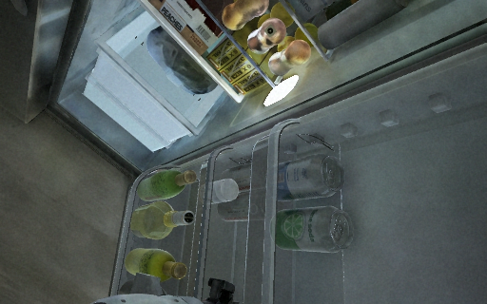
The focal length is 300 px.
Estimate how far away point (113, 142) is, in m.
1.283
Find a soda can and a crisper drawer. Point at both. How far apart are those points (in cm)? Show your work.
Soda can: pixel (321, 172), depth ≈ 42.6 cm
Crisper drawer: pixel (128, 88), depth ≈ 103.4 cm
Difference in the image plane ≈ 55.7 cm
Depth difference = 103.4 - 42.6 = 60.8 cm
Straight-line distance = √(difference in the image plane² + depth difference²) = √(55.7² + 60.8²) = 82.5 cm
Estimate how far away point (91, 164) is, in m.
1.354
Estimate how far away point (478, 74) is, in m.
0.311
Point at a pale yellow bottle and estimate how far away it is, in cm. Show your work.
Position in the image: (157, 218)
Edges: (162, 201), (162, 238)
Apparent size = 238 - 201 = 37 px
Physical size ≈ 8.4 cm
Depth = focal length · physical size / apparent size = 300 · 8.4 / 37 = 68.1 cm
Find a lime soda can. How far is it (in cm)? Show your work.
Position in the image: (298, 222)
Edges: (314, 207), (314, 251)
Apparent size = 251 - 207 = 44 px
Physical size ≈ 6.3 cm
Depth = focal length · physical size / apparent size = 300 · 6.3 / 44 = 43.0 cm
